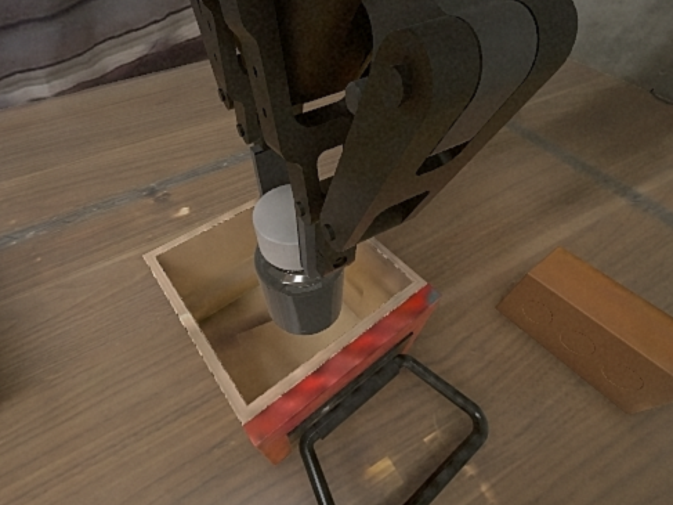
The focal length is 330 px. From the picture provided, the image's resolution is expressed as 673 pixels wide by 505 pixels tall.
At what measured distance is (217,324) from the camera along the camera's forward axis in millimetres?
241

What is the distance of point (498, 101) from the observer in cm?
5.1

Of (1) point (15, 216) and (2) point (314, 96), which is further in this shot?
(1) point (15, 216)

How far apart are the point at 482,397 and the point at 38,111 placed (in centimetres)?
61.7

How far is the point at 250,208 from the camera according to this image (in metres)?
0.203

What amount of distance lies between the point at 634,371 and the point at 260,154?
249 mm

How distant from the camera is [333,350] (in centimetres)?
14.8

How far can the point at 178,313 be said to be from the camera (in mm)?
153

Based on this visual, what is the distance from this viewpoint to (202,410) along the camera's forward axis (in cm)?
20.6

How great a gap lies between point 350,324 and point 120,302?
0.619 ft

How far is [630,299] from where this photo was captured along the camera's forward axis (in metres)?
0.228

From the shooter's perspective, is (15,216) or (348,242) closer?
(348,242)

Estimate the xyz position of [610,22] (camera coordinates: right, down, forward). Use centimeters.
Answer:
(38.1, -32.2, 52.7)

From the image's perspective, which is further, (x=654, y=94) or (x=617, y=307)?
(x=654, y=94)

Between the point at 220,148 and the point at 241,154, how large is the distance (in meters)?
0.029

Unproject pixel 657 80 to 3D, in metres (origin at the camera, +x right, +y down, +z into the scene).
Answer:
(0.429, -0.230, 0.508)

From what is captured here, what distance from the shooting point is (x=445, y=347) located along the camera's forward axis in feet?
0.819
